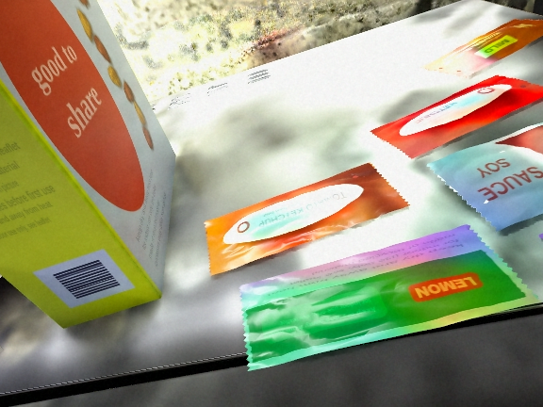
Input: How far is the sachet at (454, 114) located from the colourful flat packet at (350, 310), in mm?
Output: 125 millimetres
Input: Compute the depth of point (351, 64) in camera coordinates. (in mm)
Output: 285 millimetres
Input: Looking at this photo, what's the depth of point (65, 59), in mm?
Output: 125 millimetres
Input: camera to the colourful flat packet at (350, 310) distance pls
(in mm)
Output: 115 millimetres
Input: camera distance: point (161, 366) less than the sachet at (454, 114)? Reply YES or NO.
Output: YES
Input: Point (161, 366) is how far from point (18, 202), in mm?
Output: 73 millimetres
